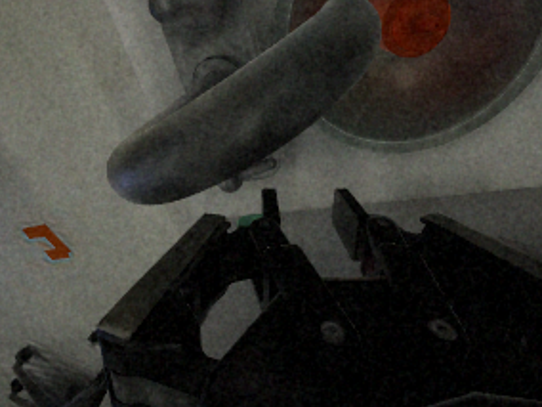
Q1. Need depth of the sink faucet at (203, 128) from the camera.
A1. 5.8 cm

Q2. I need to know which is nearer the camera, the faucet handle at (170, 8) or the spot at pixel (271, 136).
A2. The spot at pixel (271, 136)

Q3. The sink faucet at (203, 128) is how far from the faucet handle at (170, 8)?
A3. 11.1 cm

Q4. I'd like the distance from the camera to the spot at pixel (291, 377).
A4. 7.1 cm

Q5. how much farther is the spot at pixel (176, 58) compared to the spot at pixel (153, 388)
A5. 11.6 cm

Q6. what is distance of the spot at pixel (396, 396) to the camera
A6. 6.9 cm

